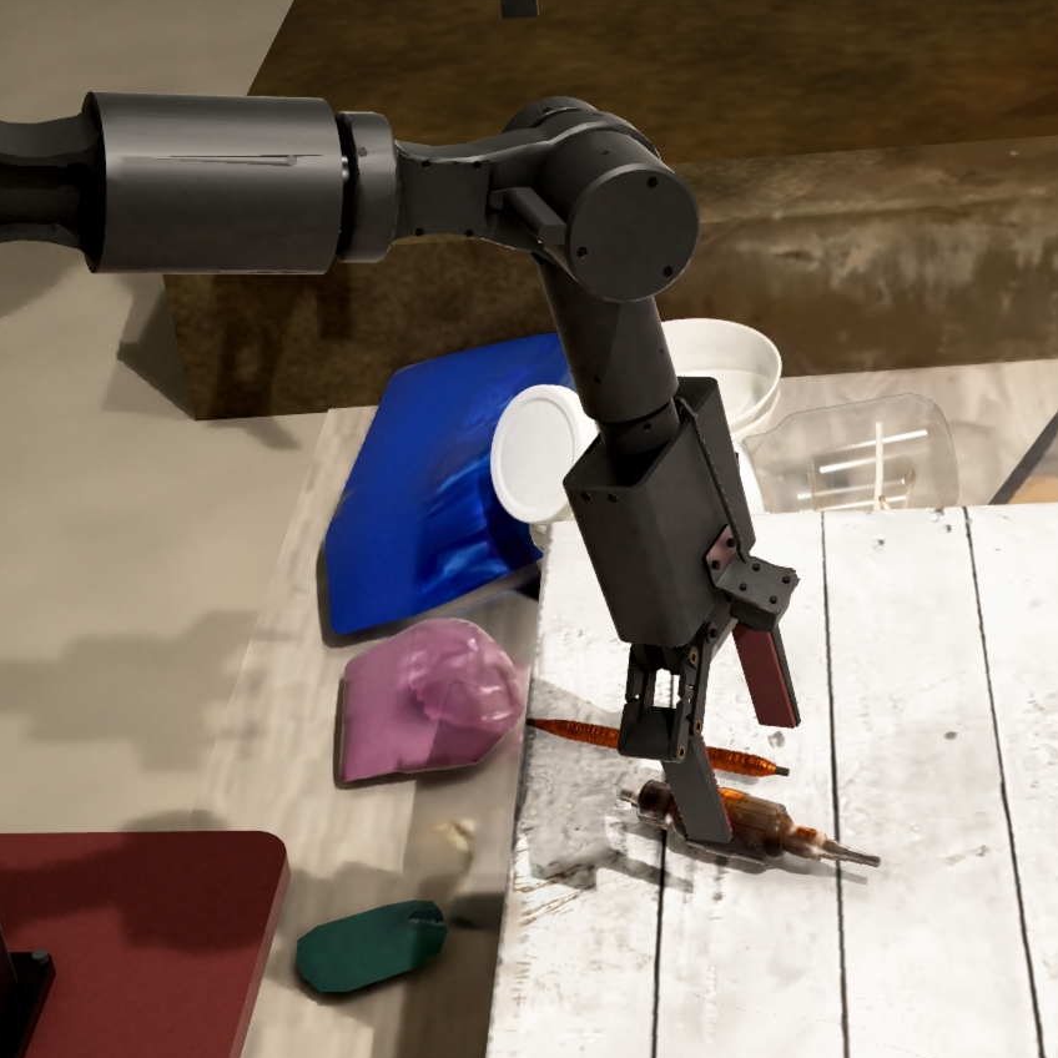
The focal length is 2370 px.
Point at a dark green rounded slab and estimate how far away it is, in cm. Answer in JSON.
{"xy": [388, 937], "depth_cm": 164.4}
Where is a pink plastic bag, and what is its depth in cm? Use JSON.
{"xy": [452, 715], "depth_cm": 178.8}
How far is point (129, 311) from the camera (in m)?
2.497
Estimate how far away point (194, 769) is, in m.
1.850
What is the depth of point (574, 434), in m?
1.841
